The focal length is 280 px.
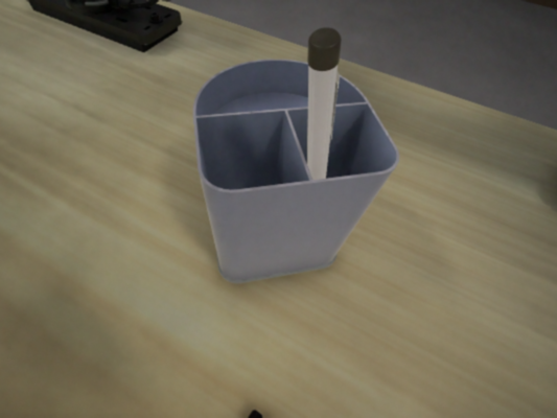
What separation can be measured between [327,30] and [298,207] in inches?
2.56

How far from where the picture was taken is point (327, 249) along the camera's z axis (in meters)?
0.164

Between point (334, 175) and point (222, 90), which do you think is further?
point (334, 175)

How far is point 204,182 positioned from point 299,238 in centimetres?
6.3

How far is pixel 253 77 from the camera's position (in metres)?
0.149

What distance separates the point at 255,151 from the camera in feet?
0.460

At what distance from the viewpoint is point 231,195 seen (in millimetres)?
98

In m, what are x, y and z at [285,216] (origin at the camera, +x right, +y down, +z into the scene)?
(0.003, 0.003, 0.120)

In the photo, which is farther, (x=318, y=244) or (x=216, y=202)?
(x=318, y=244)

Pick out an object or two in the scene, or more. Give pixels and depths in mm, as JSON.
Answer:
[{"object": "white pen", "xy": [322, 122], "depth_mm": 84}]

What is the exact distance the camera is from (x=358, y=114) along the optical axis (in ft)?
0.444

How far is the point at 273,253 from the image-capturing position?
0.152 meters

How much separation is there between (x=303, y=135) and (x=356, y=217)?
0.160ft

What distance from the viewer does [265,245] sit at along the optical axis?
14.0 cm

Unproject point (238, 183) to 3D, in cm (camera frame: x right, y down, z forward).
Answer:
(-2.3, -1.5, 15.9)

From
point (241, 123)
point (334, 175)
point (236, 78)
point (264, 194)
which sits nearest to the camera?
point (264, 194)

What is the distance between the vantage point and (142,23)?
1.003ft

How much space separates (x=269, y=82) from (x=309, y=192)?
8.1cm
